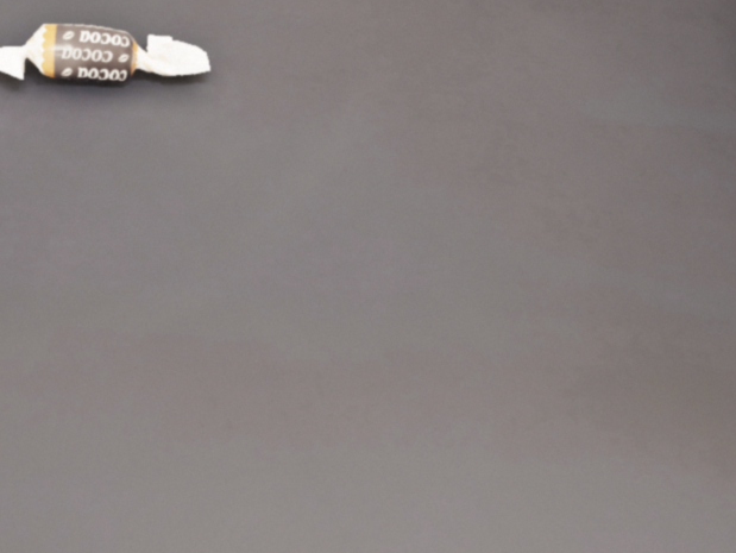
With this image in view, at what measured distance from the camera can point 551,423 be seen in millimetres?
265

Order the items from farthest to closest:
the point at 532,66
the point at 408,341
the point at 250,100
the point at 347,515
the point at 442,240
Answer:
1. the point at 532,66
2. the point at 250,100
3. the point at 442,240
4. the point at 408,341
5. the point at 347,515

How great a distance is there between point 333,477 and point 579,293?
80 millimetres

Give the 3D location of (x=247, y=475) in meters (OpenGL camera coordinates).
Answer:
(-0.024, -0.039, -0.245)

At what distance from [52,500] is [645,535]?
0.117 metres

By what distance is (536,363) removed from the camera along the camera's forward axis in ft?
0.903

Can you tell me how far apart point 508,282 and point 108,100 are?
11.2cm

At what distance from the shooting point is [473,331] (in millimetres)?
279

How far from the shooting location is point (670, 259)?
0.994 feet

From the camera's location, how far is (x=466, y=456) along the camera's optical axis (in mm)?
256

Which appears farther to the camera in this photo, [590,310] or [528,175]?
[528,175]

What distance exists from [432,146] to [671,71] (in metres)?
0.083

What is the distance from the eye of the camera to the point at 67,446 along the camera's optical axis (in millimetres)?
243

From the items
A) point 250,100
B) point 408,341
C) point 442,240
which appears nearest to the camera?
point 408,341

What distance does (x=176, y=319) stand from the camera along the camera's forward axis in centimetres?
26.8

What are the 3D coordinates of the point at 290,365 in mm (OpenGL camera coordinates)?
(-17, -19, -264)

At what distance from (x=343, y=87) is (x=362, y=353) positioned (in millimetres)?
89

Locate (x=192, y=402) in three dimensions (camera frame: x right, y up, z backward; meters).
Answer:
(-0.037, -0.026, -0.254)

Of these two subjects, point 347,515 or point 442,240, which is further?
point 442,240

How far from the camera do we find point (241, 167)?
0.990ft

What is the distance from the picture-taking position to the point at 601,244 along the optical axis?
30.3 centimetres

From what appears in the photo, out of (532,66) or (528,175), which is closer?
(528,175)
